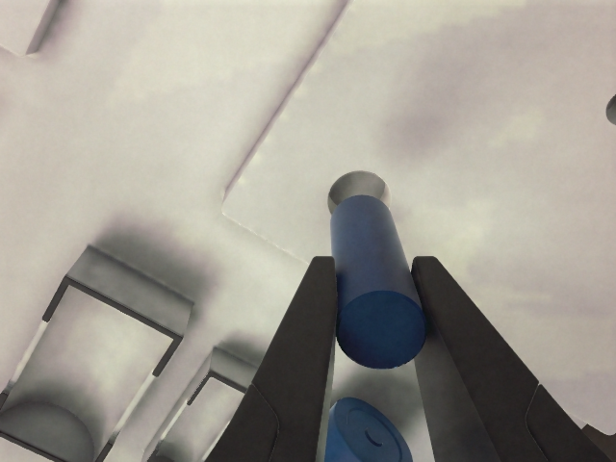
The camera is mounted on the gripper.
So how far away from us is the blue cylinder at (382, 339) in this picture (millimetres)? The camera is 101 mm from the blue cylinder at (382, 339).
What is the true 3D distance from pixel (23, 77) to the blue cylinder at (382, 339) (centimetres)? They're about 12.9 cm apart.
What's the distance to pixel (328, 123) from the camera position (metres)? Around 0.157 m.
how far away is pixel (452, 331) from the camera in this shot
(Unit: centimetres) Its depth is about 9.4 cm.
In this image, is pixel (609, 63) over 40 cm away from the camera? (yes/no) No.
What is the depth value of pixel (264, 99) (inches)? I'd estimate 6.6 in.
